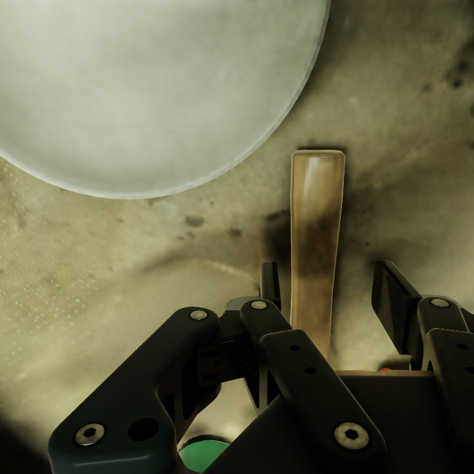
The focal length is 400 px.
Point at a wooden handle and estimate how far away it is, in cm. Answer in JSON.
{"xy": [314, 182], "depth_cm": 17.7}
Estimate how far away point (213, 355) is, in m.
0.12
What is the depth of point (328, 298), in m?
0.20
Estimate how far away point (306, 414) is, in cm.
7.6
